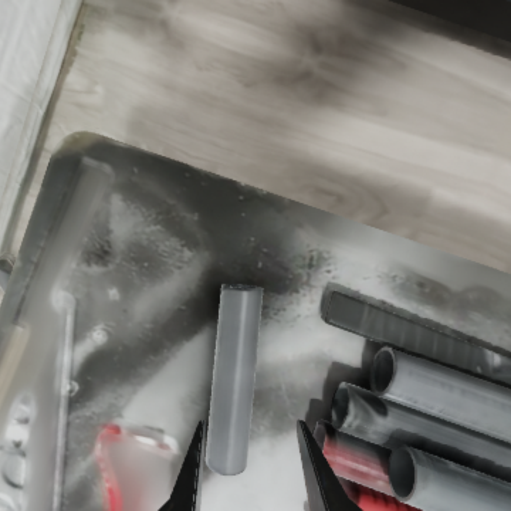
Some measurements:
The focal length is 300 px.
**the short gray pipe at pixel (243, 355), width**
Approximately 2.1 cm.

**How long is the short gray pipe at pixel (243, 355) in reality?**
close to 9.2 cm

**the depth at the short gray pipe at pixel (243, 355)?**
Its depth is about 14.8 cm.

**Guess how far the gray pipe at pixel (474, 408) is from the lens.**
It's 13.8 cm away.

